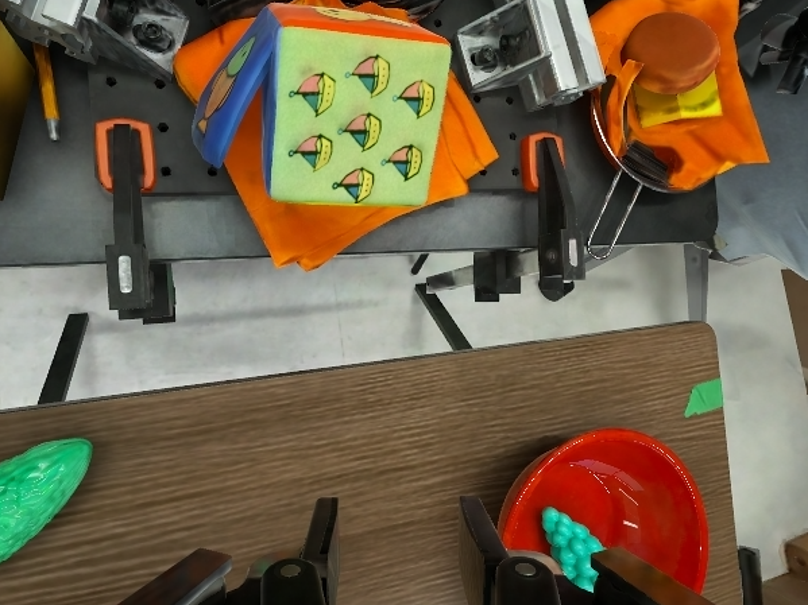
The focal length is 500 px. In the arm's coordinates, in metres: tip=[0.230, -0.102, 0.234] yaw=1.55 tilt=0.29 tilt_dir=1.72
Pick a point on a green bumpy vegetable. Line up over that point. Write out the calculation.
Green bumpy vegetable: pixel (57, 466)
Going straight down, the gripper lands at: (309, 412)
Offset right in the picture ≈ -0.132 m
Offset up in the picture ≈ -0.013 m
Picture right, in the arm's axes = (cos(yaw), sin(yaw)) = (cos(1.55), sin(1.55)) = (0.021, 1.000)
Picture up, in the arm's axes = (-sin(yaw), cos(yaw)) = (-1.000, 0.021)
Move = offset right × picture right + offset up × picture up = -0.132 × (0.021, 1.000) + (-0.013) × (-1.000, 0.021) = (0.010, -0.132) m
Target = tip + move = (0.230, -0.102) + (0.010, -0.132) = (0.240, -0.234) m
Length of the move = √(0.010² + (-0.132)²) = 0.132 m
Lined up before moving (within 0.02 m)? 0.132 ≥ 0.02, so no
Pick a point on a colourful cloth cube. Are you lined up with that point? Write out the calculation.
Colourful cloth cube: pixel (319, 127)
Going straight down, the gripper lands at: (309, 412)
Offset right in the picture ≈ -0.013 m
Offset up in the picture ≈ 0.145 m
Picture right, in the arm's axes = (cos(yaw), sin(yaw)) = (cos(1.55), sin(1.55)) = (0.021, 1.000)
Picture up, in the arm's axes = (-sin(yaw), cos(yaw)) = (-1.000, 0.021)
Move = offset right × picture right + offset up × picture up = -0.013 × (0.021, 1.000) + 0.145 × (-1.000, 0.021) = (-0.145, -0.010) m
Target = tip + move = (0.230, -0.102) + (-0.145, -0.010) = (0.085, -0.112) m
Length of the move = √((-0.145)² + (-0.010)²) = 0.145 m
Lined up (within 0.02 m)? 0.145 ≥ 0.02, so no
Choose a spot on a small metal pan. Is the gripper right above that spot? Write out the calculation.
Small metal pan: pixel (646, 183)
Going straight down, the gripper lands at: (309, 412)
Offset right in the picture ≈ 0.243 m
Offset up in the picture ≈ 0.157 m
Picture right, in the arm's axes = (cos(yaw), sin(yaw)) = (cos(1.55), sin(1.55)) = (0.021, 1.000)
Picture up, in the arm's axes = (-sin(yaw), cos(yaw)) = (-1.000, 0.021)
Move = offset right × picture right + offset up × picture up = 0.243 × (0.021, 1.000) + 0.157 × (-1.000, 0.021) = (-0.152, 0.246) m
Target = tip + move = (0.230, -0.102) + (-0.152, 0.246) = (0.078, 0.144) m
Length of the move = √((-0.152)² + 0.246²) = 0.289 m
Lined up (within 0.02 m)? 0.289 ≥ 0.02, so no
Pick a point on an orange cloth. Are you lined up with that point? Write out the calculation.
Orange cloth: pixel (723, 140)
Going straight down, the gripper lands at: (309, 412)
Offset right in the picture ≈ 0.308 m
Offset up in the picture ≈ 0.191 m
Picture right, in the arm's axes = (cos(yaw), sin(yaw)) = (cos(1.55), sin(1.55)) = (0.021, 1.000)
Picture up, in the arm's axes = (-sin(yaw), cos(yaw)) = (-1.000, 0.021)
Move = offset right × picture right + offset up × picture up = 0.308 × (0.021, 1.000) + 0.191 × (-1.000, 0.021) = (-0.185, 0.312) m
Target = tip + move = (0.230, -0.102) + (-0.185, 0.312) = (0.045, 0.210) m
Length of the move = √((-0.185)² + 0.312²) = 0.363 m
Lined up (within 0.02 m)? 0.363 ≥ 0.02, so no
